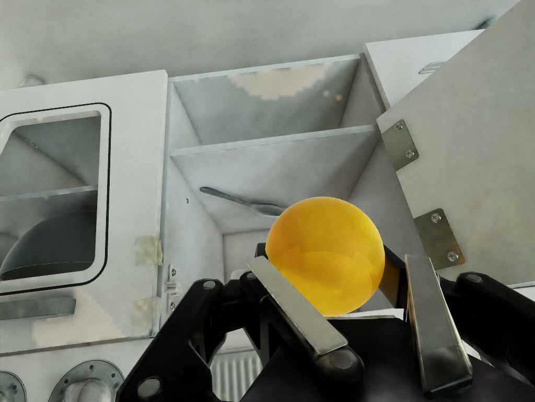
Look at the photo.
> what depth is the grey spoon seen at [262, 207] at
Roughly is fine.
0.44 m
> If the gripper were to line up with the grey spoon, would it shift left or right?
left
